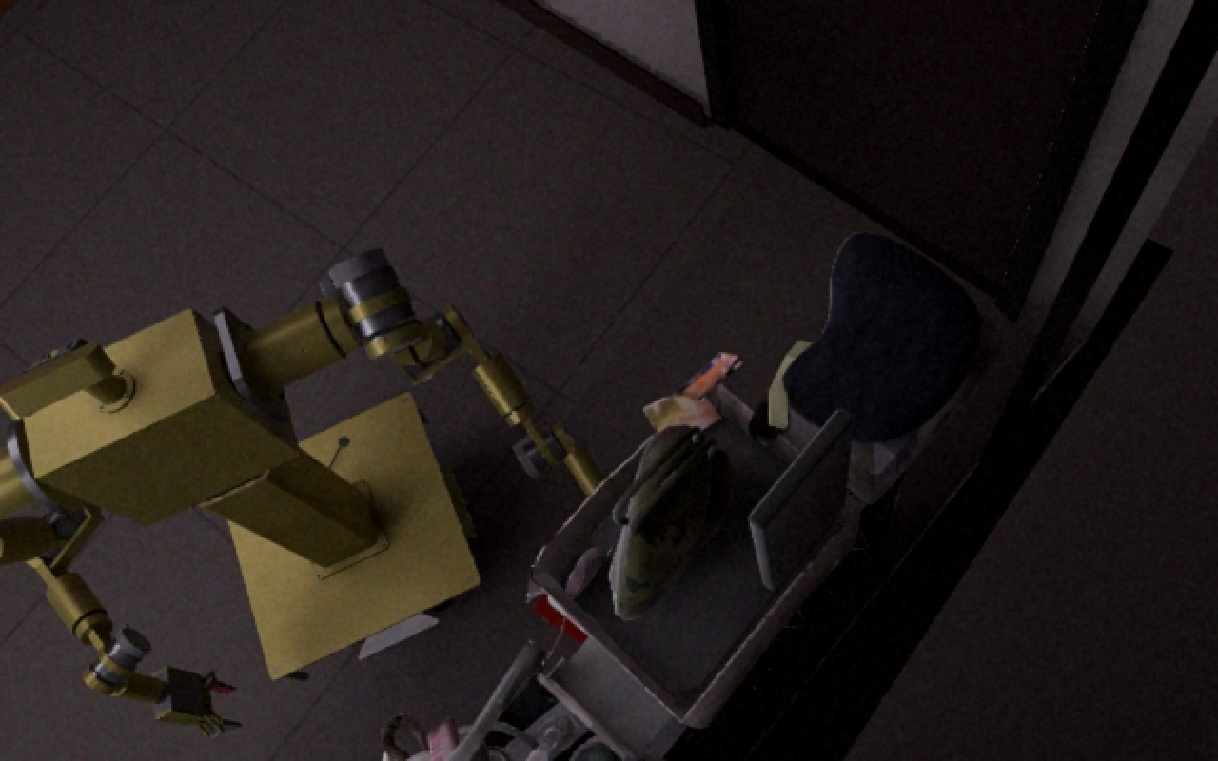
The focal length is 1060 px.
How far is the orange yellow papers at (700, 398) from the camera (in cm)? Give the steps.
Physical span ≈ 7.2 cm
Edge pixels: (687, 380), (716, 420)
Apparent span = √((716 - 687)² + (420 - 380)²) = 49 px
Depth = focal length · physical span / apparent span = 1060 · 7.2 / 49 = 155.8 cm
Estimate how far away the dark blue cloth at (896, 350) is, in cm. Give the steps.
Physical span ≈ 19.6 cm
Edge pixels: (828, 320), (964, 381)
Apparent span = √((964 - 828)² + (381 - 320)²) = 149 px
Depth = focal length · physical span / apparent span = 1060 · 19.6 / 149 = 139.4 cm
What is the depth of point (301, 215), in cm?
308.5
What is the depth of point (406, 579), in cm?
231.1
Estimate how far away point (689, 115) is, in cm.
293.9
